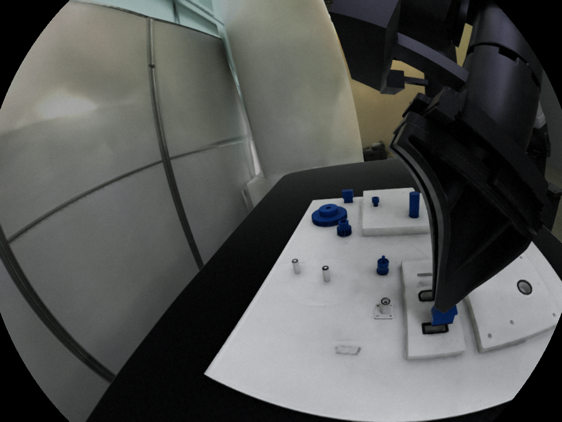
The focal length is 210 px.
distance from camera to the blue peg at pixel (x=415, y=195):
24 cm
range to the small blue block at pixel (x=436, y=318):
11 cm
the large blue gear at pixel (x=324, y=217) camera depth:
34 cm
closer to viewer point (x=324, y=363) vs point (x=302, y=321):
point (x=324, y=363)
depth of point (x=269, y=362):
14 cm
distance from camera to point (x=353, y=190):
46 cm
